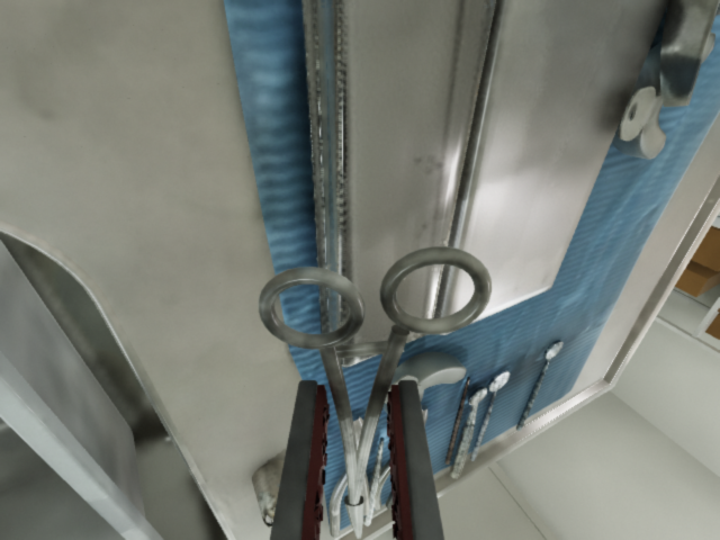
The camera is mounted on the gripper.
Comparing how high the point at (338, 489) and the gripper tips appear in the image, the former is lower.
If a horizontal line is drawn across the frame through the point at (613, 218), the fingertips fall below it.
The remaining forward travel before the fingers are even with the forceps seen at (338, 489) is 5.6 cm.
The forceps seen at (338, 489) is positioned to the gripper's left.
